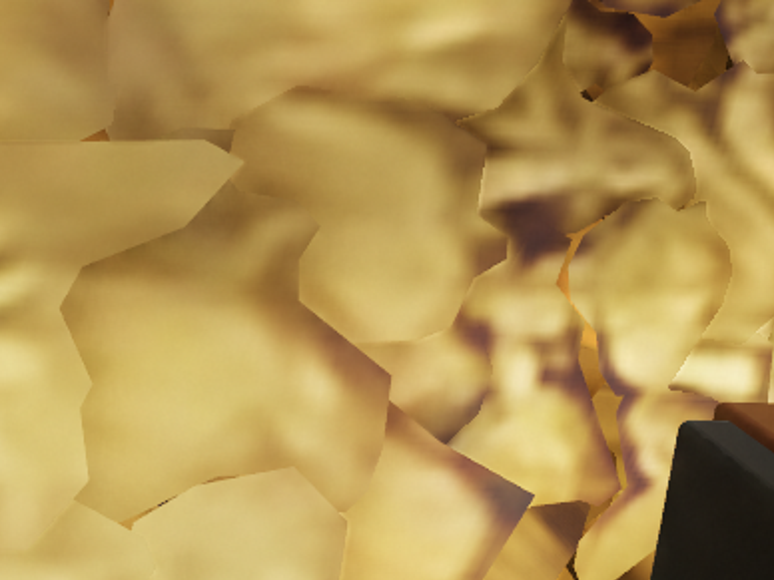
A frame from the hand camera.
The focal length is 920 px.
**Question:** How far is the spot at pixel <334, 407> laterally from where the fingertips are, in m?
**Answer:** 0.016 m to the right

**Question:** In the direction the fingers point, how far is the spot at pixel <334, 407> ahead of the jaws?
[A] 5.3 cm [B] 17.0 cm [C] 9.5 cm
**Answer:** A

